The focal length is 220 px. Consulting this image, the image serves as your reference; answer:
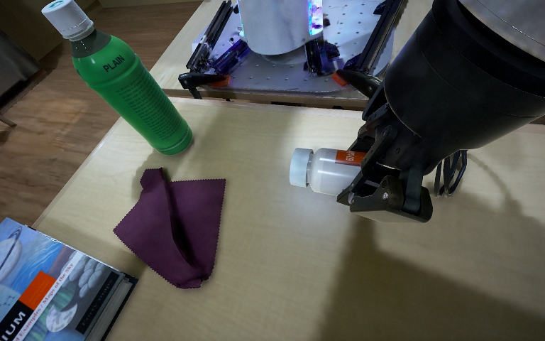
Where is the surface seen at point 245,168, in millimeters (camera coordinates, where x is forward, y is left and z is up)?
(330, 39, 4)

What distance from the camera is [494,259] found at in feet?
0.718

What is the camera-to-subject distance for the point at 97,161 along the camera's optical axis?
0.396m

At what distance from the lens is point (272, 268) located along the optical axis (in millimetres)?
252

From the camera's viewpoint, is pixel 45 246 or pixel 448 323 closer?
pixel 448 323

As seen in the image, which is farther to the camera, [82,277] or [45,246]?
[45,246]

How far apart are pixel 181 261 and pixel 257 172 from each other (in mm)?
148

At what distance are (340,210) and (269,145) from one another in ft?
0.471

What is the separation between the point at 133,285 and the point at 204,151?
201mm

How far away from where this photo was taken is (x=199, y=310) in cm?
24.4

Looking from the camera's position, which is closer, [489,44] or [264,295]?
[489,44]

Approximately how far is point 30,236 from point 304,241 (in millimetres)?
365

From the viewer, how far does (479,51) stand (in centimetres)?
8.7

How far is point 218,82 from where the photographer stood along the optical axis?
1.562ft

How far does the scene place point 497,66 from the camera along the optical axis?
8.5 centimetres

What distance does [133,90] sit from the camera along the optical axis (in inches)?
10.48

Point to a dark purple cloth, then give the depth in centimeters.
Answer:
(167,213), 29.7 centimeters

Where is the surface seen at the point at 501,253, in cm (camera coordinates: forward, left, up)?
(22.1, -22.5, -8.1)
